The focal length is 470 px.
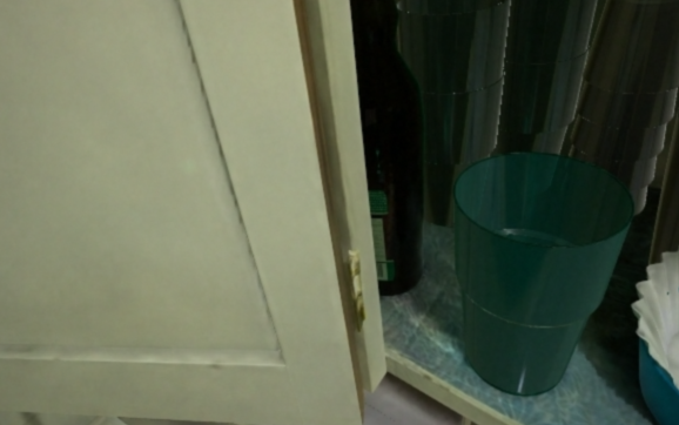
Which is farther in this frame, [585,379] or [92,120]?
[585,379]

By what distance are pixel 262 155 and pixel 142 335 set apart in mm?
182

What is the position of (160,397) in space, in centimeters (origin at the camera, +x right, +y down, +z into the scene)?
(-13.0, 13.3, 33.5)

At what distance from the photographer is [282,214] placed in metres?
0.222

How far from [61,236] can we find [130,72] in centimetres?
12.2

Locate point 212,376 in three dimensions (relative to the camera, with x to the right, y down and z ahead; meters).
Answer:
(-0.086, 0.109, 0.312)

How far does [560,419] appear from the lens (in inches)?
12.06

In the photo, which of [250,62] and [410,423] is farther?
[410,423]

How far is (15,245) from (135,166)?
111mm

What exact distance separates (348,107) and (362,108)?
7.2 centimetres

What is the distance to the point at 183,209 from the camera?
9.43 inches

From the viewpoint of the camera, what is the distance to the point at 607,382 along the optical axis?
323 millimetres

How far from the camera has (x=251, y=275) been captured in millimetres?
265

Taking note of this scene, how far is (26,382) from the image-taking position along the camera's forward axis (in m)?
0.341

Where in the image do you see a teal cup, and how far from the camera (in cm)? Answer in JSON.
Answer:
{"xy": [531, 314], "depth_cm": 25.8}

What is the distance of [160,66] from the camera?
19.2 cm

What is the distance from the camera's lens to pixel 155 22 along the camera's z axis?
180 mm

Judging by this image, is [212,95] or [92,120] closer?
[212,95]
